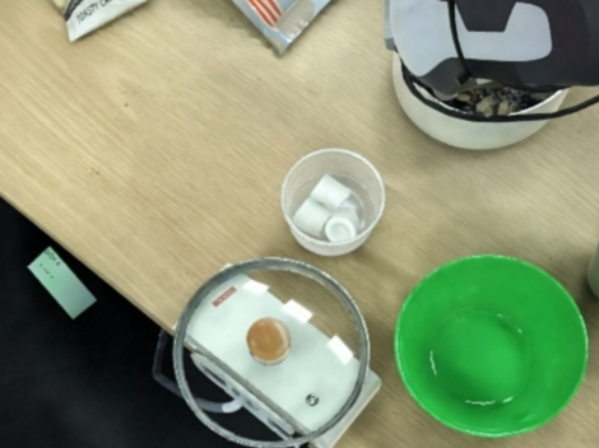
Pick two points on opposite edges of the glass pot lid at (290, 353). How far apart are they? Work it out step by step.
Physical span: about 16.8 cm
Edges: (172, 353), (369, 353)
Span in pixels = 369 - 172 = 197 px
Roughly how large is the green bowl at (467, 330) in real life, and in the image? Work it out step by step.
Physical span: about 15.7 cm
Edges: (394, 346), (587, 346)
Span in pixels = 587 - 394 = 193 px
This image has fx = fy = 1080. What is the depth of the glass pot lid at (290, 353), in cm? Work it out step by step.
Depth = focal length * physical span / span in pixels = 1080 * 16.8 / 197 = 92.1 cm
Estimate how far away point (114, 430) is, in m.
1.76
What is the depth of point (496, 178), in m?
1.01
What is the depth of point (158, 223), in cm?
104.0
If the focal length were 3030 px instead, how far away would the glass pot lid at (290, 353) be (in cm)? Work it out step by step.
Depth = focal length * physical span / span in pixels = 3030 * 16.8 / 197 = 258.4 cm
